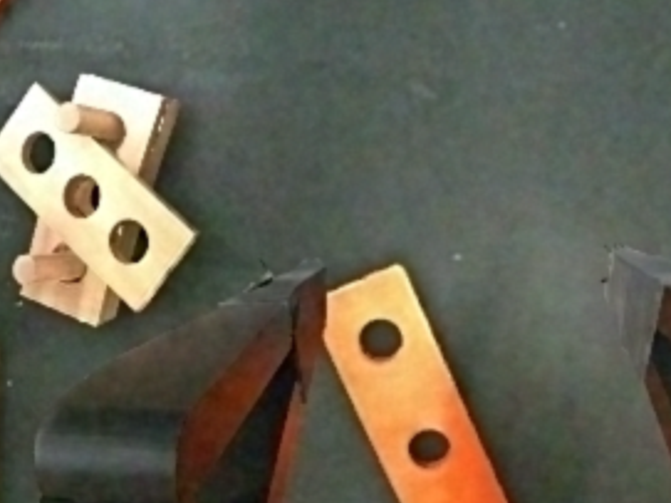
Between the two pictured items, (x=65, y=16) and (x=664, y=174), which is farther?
(x=65, y=16)

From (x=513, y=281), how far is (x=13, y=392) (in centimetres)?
17.1

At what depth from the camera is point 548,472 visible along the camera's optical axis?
0.651ft

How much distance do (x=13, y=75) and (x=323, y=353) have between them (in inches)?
5.45

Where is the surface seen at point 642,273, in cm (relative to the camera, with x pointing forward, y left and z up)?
(11.8, -5.6, -0.4)

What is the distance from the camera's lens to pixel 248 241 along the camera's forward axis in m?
0.205

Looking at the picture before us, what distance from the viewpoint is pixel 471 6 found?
0.191 metres

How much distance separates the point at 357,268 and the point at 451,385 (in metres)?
0.044

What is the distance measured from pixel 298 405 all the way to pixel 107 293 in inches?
3.70

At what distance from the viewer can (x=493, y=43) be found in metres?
0.191

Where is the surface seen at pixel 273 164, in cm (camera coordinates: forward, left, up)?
(20.2, 1.8, 2.5)

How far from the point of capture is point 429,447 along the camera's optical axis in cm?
20.3

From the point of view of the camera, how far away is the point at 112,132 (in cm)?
19.0

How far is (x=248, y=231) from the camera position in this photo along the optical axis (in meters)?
0.205

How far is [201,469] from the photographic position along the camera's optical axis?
80 millimetres
